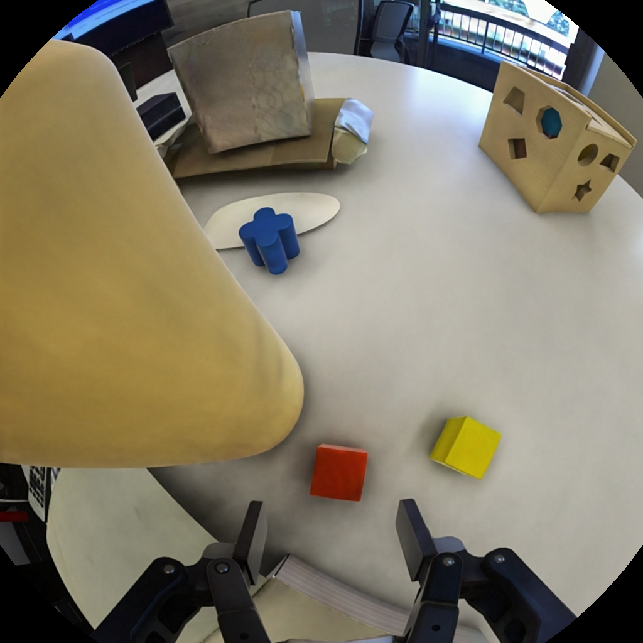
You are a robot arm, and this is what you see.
### So how far away from us is the yellow block at pixel 475,439 in this picture?
The camera is 130 mm from the yellow block at pixel 475,439.

### 100 mm — is the wooden shape sorter cube at pixel 515,90 closer than that to the camera? Reply YES or NO.
NO

### How far away from the viewer does the red block at pixel 349,466 sit?
It's about 135 mm away.

### Order point 252,486 and the blue block at pixel 263,233 by distance to the camera: which is closest?
Point 252,486, I think.

### Which has more distance from the camera: point 226,191 or point 282,376?
Point 226,191 is deeper.

### How long would a straight line from the red block at pixel 349,466 to the yellow block at pixel 475,439 be?
approx 76 mm

### Checking: how far is point 548,157 from my camera right now?
Maybe 173 mm.

